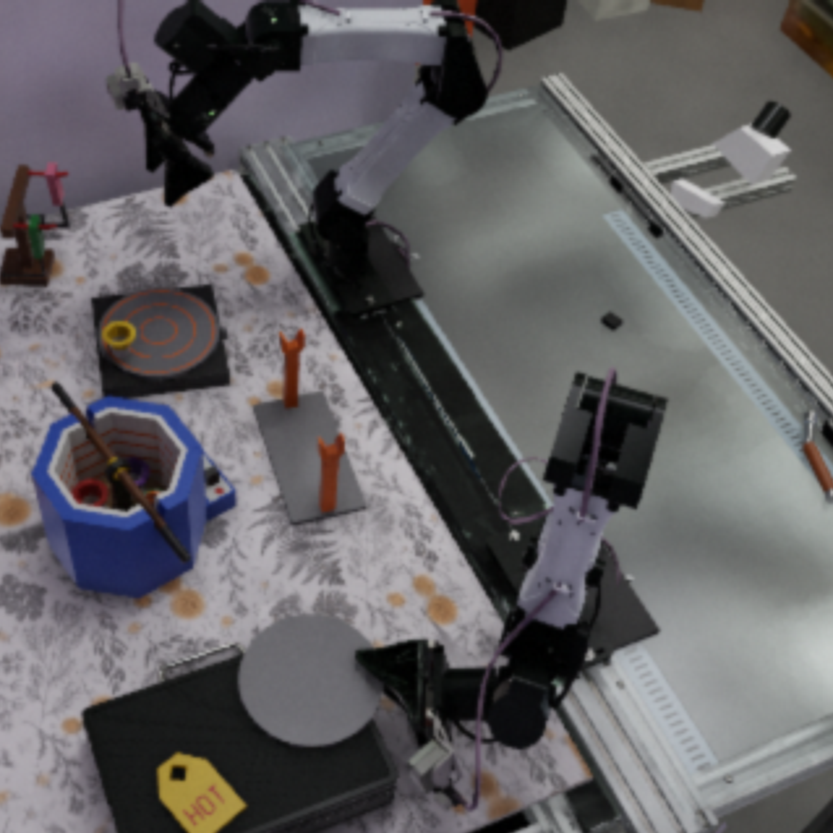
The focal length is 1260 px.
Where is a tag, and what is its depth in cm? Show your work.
Pixel: (212, 808)
Opposite edges: (166, 762), (224, 827)
Size in the image = sqrt((224 - 166)**2 + (827 - 762)**2) = 87 px
Actual size ~ 9.2 cm
Distance from the camera = focal length * actual size / size in the image = 1260 * 9.2 / 87 = 133.2 cm
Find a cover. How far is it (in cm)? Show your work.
Pixel: (317, 677)
Opposite edges: (242, 699), (362, 667)
Size in the image = sqrt((362 - 242)**2 + (699 - 667)**2) = 124 px
Actual size ~ 13.7 cm
Distance from the camera = focal length * actual size / size in the image = 1260 * 13.7 / 124 = 139.2 cm
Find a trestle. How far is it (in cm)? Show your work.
Pixel: (317, 487)
Opposite edges: (264, 440), (334, 417)
Size in the image = sqrt((334 - 264)**2 + (440 - 417)**2) = 74 px
Actual size ~ 10.2 cm
Distance from the camera = focal length * actual size / size in the image = 1260 * 10.2 / 74 = 173.7 cm
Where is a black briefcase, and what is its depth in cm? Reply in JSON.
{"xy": [121, 742], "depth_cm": 133.4}
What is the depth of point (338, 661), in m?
1.396
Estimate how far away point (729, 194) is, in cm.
202.8
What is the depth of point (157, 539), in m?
1.449
